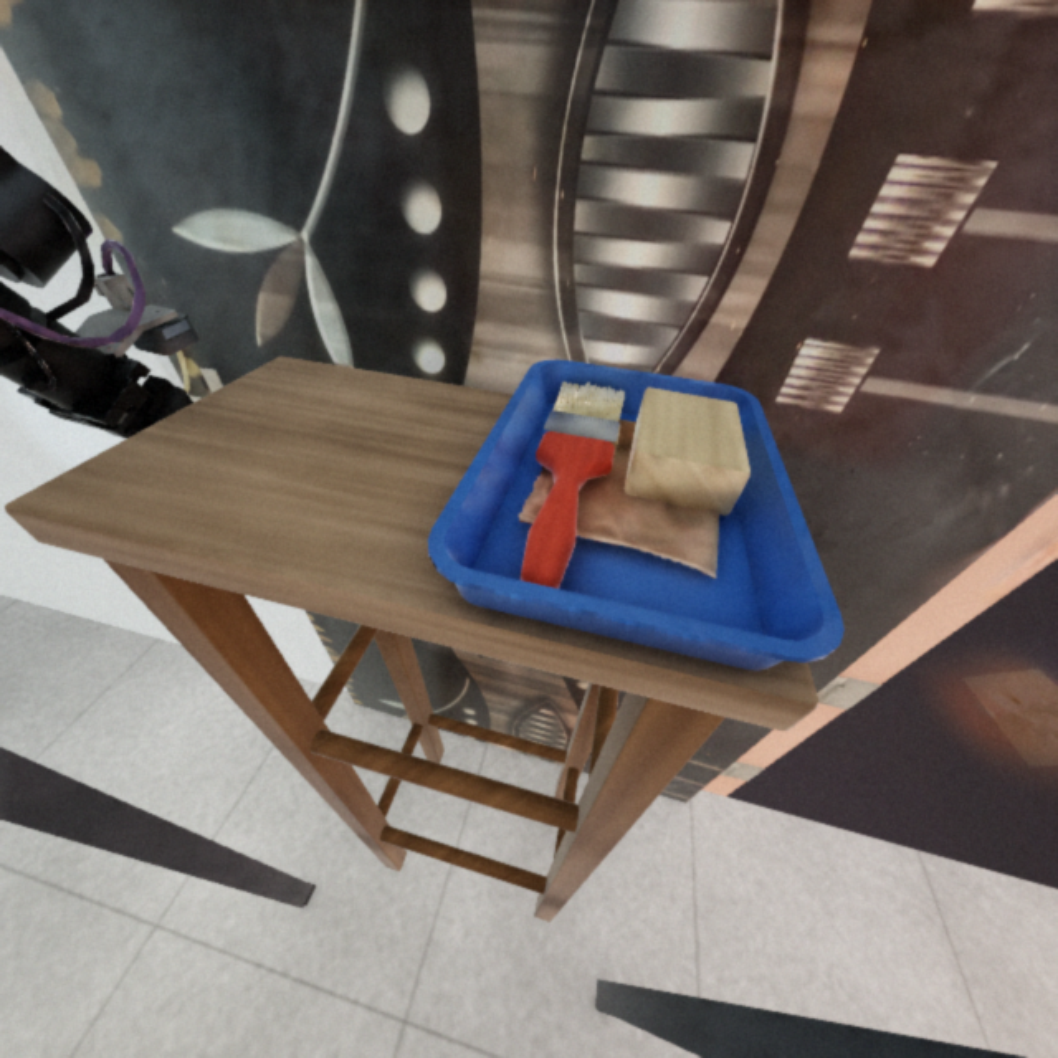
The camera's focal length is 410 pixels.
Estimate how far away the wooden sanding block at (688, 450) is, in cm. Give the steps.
True size ≈ 6.3 cm
Edge pixels: (633, 439), (748, 462)
Size in the image = √((748 − 633)² + (462 − 439)²) = 117 px
Distance from the camera = focal length × true size / size in the image = 410 × 6.3 / 117 = 22.1 cm
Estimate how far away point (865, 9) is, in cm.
24.4
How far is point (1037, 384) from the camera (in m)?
0.341
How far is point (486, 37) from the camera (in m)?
0.290
